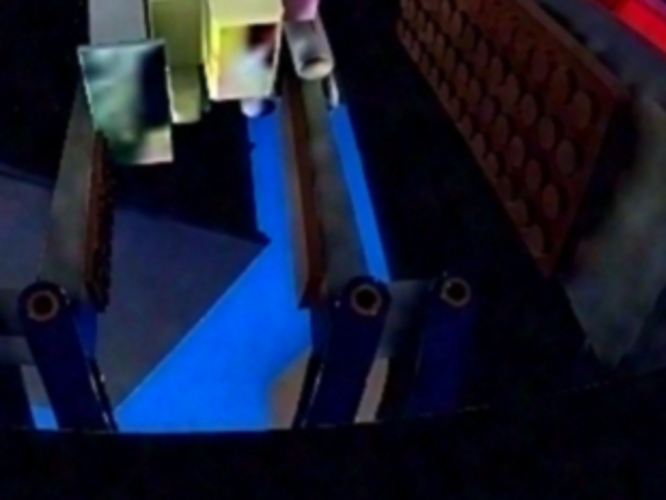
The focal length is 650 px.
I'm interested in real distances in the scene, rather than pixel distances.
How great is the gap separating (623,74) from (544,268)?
20 millimetres

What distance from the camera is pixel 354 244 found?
0.436 feet

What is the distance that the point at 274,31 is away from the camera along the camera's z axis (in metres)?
0.126

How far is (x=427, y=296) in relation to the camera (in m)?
0.129

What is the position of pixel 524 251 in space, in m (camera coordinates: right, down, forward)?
(0.078, 0.003, 0.260)

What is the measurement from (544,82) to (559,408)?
0.041m

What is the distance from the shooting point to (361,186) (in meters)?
1.558

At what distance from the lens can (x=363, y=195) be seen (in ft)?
5.205

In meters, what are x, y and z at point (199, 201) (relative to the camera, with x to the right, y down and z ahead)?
(-0.145, -0.052, 0.698)

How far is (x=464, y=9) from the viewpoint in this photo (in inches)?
2.92

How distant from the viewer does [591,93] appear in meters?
0.051

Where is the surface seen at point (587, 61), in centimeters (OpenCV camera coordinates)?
(2.3, -1.5, 5.2)

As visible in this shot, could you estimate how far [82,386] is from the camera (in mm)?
107

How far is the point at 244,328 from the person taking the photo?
80.54 inches
